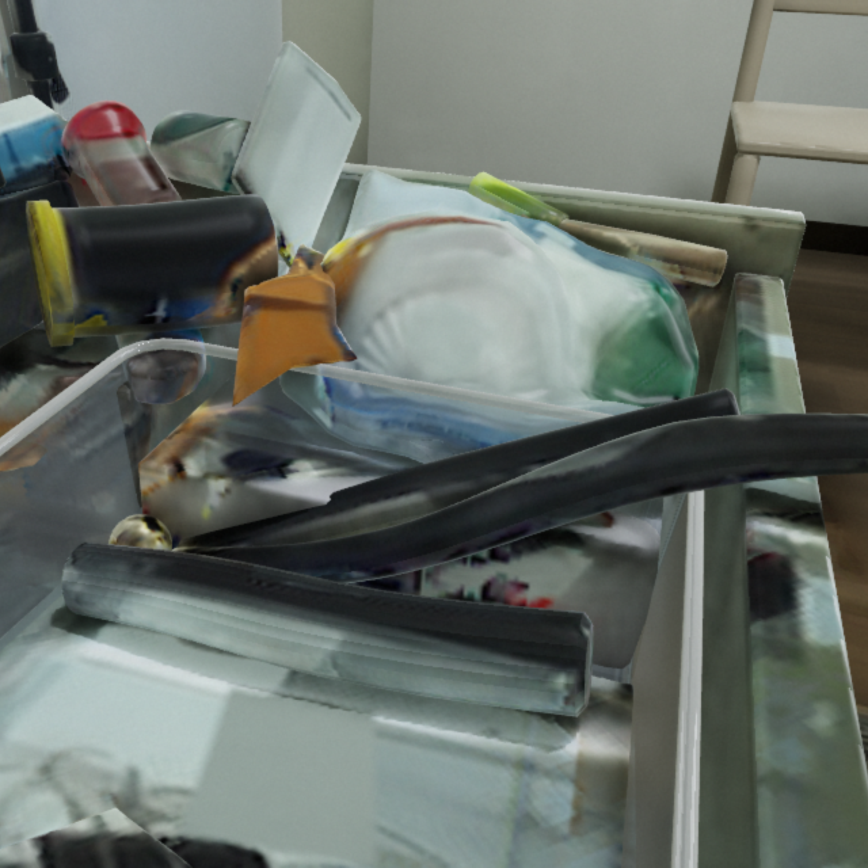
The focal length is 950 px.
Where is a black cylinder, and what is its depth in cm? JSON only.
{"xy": [113, 270], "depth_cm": 26.9}
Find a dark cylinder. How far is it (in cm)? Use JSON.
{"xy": [365, 646], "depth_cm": 20.7}
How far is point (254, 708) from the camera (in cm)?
21.1
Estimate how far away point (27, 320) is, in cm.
32.8
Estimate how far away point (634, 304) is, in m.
0.288
